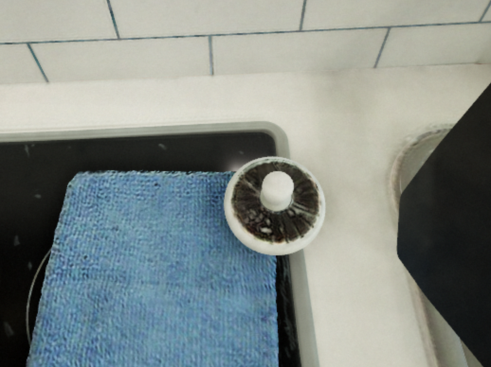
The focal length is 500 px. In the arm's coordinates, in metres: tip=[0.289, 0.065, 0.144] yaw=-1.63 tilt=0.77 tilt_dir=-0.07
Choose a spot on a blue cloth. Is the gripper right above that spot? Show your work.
Blue cloth: at (183, 326)
Spot straight below the gripper: (214, 346)
Gap right in the picture ≈ -0.015 m
Gap up in the picture ≈ 0.008 m
Picture right, in the arm's axes = (cos(yaw), sin(yaw)) = (cos(-1.63), sin(-1.63)) = (-0.059, -0.998)
Picture up, in the arm's axes = (-sin(yaw), cos(yaw)) = (0.998, -0.059)
Move = gap right × picture right + gap up × picture up = -0.015 × (-0.059, -0.998) + 0.008 × (0.998, -0.059) = (0.009, 0.014) m
Goal = tip + move = (0.289, 0.065) + (0.009, 0.014) = (0.298, 0.079) m
Distance to move = √(0.009² + 0.014²) = 0.017 m
Lined up (within 0.02 m)? 0.017 < 0.02, so yes
